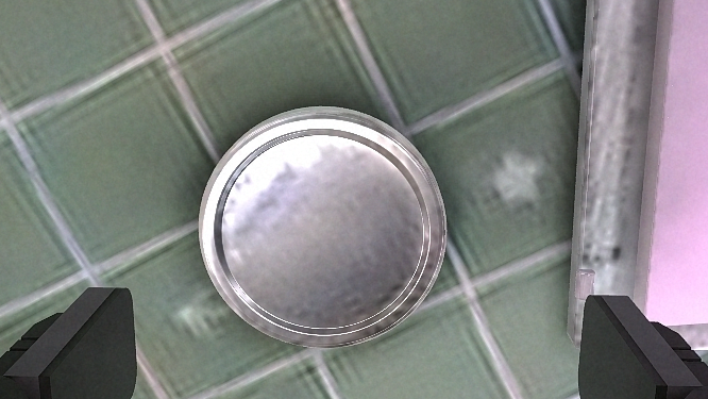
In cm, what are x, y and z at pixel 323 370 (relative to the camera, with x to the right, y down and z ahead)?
(-0.9, 5.1, 23.3)

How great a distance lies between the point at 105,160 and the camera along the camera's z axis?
0.714 ft

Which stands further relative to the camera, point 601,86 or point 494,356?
point 494,356

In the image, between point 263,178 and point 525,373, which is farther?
point 525,373

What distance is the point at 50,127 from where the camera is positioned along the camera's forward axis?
8.49 inches

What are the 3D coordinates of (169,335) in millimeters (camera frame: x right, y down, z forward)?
(-55, 40, 231)

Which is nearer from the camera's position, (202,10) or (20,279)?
(202,10)

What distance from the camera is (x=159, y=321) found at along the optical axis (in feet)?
0.754

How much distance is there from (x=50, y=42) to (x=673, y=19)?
6.35 inches

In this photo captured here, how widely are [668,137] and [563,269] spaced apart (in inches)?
1.97

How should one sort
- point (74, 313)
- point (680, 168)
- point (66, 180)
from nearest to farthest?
point (74, 313) < point (680, 168) < point (66, 180)

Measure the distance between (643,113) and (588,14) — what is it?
3.0 centimetres

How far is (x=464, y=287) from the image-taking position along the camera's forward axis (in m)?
0.225

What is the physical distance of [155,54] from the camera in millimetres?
210

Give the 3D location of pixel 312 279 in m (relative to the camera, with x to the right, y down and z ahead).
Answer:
(-0.011, 0.022, 0.210)

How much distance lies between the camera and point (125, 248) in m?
0.224

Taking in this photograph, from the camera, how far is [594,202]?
0.208 meters

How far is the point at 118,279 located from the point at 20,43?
71mm

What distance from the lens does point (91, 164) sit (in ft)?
0.716

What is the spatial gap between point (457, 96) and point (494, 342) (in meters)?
0.074

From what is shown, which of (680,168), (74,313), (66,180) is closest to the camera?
(74,313)

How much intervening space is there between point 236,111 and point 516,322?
101 millimetres

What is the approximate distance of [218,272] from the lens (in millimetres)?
210
